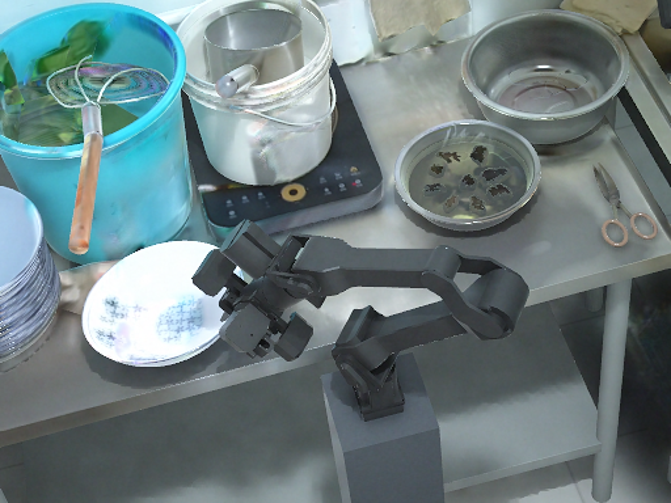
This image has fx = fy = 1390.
Distance of the large steel bowl at (536, 54) from camera < 10 ft?
A: No B: Yes
B: Yes

Estimate the distance that separates the steel pot at (270, 38) and the large steel bowl at (536, 54).
A: 3.3 ft B: 6.9 ft C: 14.6 ft D: 1.6 ft
D: 1.6 ft

How far back from the lens is the steel pot at (270, 38)?
A: 7.4 ft B: 5.2 ft
A: 7.4 ft

Checking: how far is point (485, 121) from the scissors at (607, 189)?
A: 1.5 ft B: 0.7 ft
B: 0.7 ft

What's the depth to the wire mesh strainer at (93, 140)?
A: 6.3 ft B: 9.6 ft C: 14.6 ft
A: 6.3 ft

Distance of the scissors at (607, 189) from the lens?
A: 3.5 ft B: 15.1 ft C: 7.3 ft D: 1.7 ft
C: 7.3 ft

Camera-to-point (292, 432) range?
A: 4.3 ft B: 8.6 ft C: 6.1 ft D: 3.1 ft
B: 8.6 ft

Range to point (304, 472)?
A: 17.2 ft B: 8.4 ft
B: 8.4 ft

